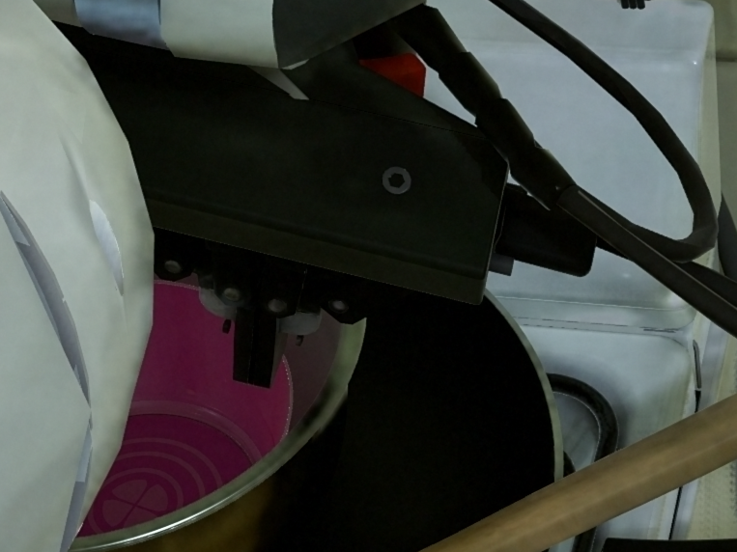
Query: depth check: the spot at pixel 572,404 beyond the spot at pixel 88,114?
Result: yes
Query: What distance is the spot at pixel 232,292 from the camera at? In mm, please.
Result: 876 millimetres
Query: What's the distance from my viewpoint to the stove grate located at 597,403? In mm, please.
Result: 1038 millimetres
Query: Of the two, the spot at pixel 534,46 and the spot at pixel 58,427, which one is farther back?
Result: the spot at pixel 534,46
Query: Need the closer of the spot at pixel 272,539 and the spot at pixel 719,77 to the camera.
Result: the spot at pixel 272,539
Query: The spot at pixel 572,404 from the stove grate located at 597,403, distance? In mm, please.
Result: 18 millimetres
